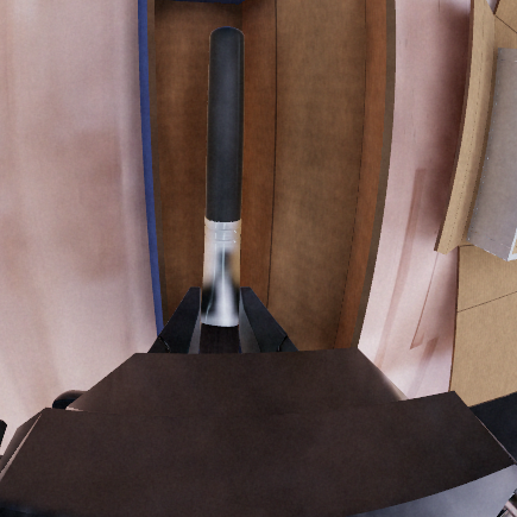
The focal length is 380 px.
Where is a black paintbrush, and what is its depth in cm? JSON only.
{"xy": [219, 253], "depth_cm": 13.5}
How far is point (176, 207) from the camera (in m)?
0.165
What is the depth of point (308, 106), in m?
0.119
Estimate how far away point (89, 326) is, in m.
0.175
